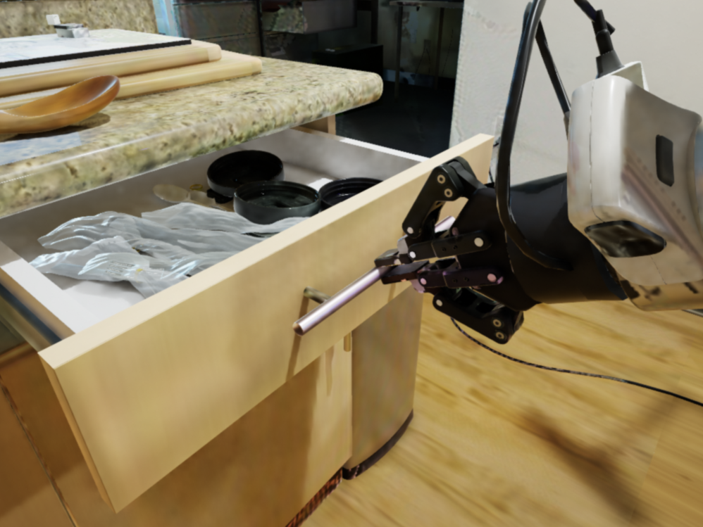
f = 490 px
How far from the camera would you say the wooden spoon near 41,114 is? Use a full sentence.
The wooden spoon near 41,114 sits 16.6in from the camera.
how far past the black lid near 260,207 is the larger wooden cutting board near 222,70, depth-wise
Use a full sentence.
Seen from the camera, the larger wooden cutting board near 222,70 lies further off than the black lid near 260,207 by about 3.3in.
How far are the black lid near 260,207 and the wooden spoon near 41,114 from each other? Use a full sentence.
Measured point to point, the black lid near 260,207 and the wooden spoon near 41,114 are 8.1in apart.
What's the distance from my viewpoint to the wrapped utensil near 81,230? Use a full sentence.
In camera coordinates, the wrapped utensil near 81,230 has a depth of 18.8in.
